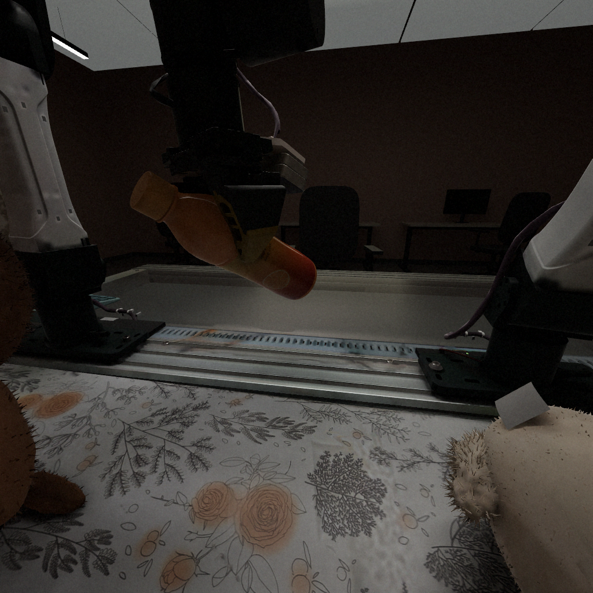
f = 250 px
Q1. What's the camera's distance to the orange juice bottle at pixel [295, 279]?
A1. The depth is 11.6 inches.

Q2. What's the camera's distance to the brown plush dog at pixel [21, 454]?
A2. The depth is 4.1 inches.

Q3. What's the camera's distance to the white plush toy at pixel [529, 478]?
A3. The depth is 4.8 inches.

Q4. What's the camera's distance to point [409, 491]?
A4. The depth is 7.6 inches.

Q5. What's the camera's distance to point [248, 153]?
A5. The depth is 7.6 inches.

